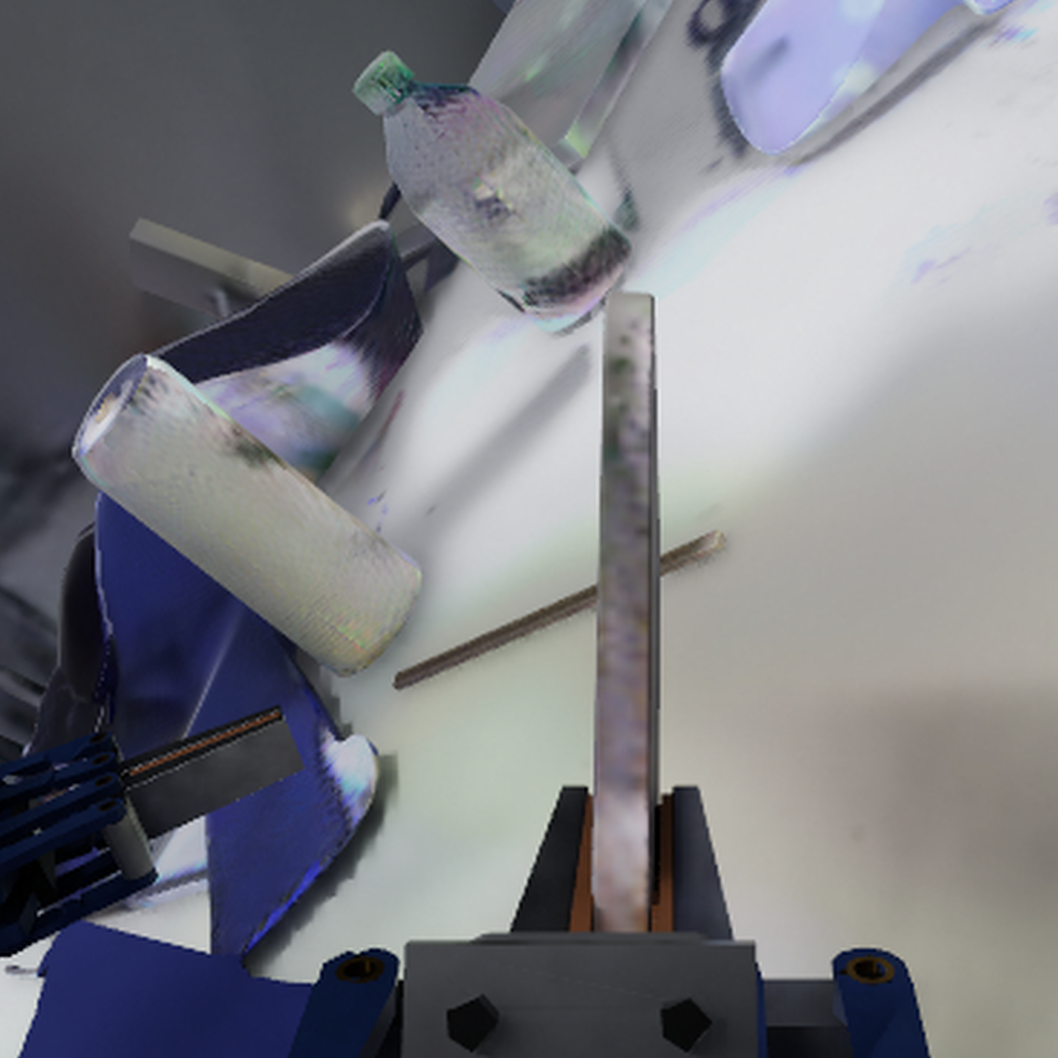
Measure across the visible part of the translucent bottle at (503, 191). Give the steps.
Physical size: about 8.0 cm
Edge pixels: (448, 247), (547, 148)
Size in the image = sqrt((547 - 448)^2 + (247 - 148)^2) = 140 px
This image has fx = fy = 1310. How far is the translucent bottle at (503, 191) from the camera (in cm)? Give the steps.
Depth = focal length * physical size / size in the image = 1310 * 8.0 / 140 = 74.9 cm
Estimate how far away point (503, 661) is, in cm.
61.2
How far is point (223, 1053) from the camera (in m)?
0.526
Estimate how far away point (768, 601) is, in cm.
50.3
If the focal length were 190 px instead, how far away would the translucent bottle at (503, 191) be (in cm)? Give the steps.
Depth = focal length * physical size / size in the image = 190 * 8.0 / 140 = 10.9 cm
